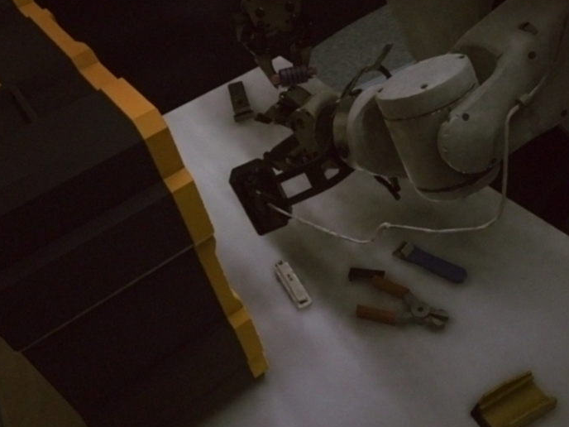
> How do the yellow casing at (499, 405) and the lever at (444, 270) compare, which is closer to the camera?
yellow casing
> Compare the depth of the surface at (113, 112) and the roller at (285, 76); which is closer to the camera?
surface at (113, 112)
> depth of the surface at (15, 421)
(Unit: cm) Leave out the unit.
60.8
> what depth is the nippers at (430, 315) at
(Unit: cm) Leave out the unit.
56.3
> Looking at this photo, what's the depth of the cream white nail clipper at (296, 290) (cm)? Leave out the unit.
61.5
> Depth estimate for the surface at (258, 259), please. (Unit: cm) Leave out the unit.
67.5
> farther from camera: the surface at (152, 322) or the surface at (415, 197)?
surface at (415, 197)
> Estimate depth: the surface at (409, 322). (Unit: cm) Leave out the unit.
56.6
